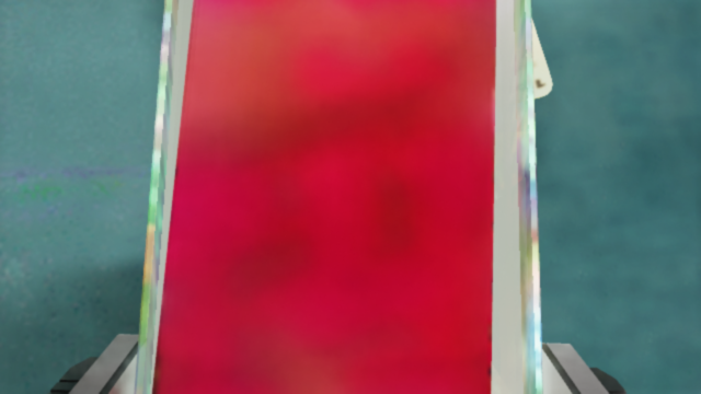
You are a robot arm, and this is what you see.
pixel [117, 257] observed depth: 9.5in.
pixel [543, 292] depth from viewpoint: 10.1in.
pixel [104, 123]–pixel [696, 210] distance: 9.0in.
